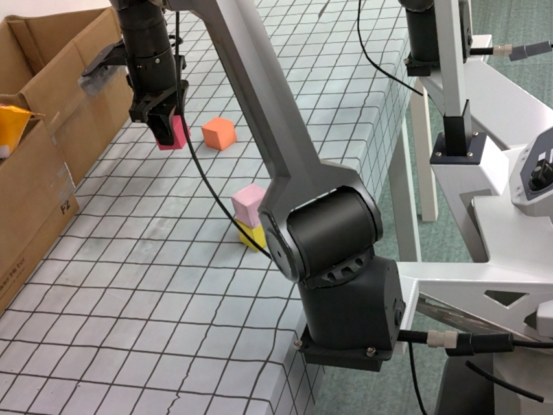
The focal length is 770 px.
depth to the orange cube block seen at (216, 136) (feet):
3.8
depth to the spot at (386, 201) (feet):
7.5
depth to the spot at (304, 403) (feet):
2.8
